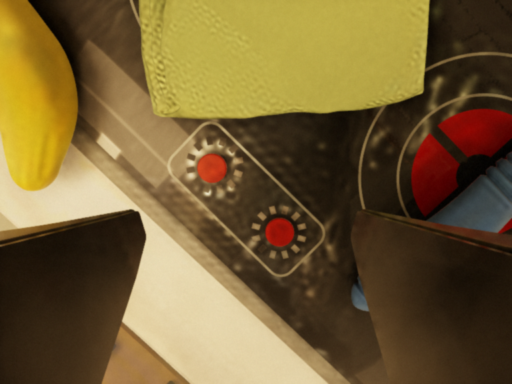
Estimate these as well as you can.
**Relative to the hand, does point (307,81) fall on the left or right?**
It's right for point (307,81).

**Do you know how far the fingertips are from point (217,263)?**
approx 5.7 centimeters

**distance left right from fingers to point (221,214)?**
Around 1.2 centimeters left.

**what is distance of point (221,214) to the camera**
I'd say 16.1 centimeters.

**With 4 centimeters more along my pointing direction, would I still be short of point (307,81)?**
Yep.

